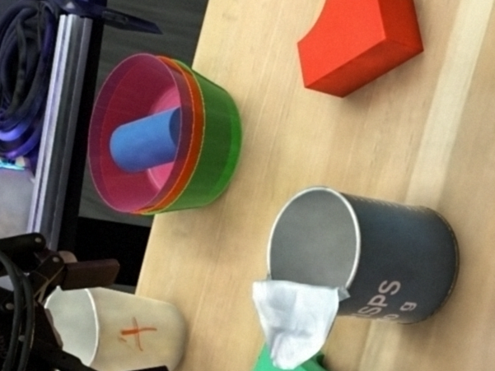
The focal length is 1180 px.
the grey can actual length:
12.7 cm.
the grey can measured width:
8.6 cm.
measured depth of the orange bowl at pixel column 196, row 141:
83.9 cm.
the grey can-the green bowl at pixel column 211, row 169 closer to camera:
The grey can.
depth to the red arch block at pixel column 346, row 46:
75.5 cm.
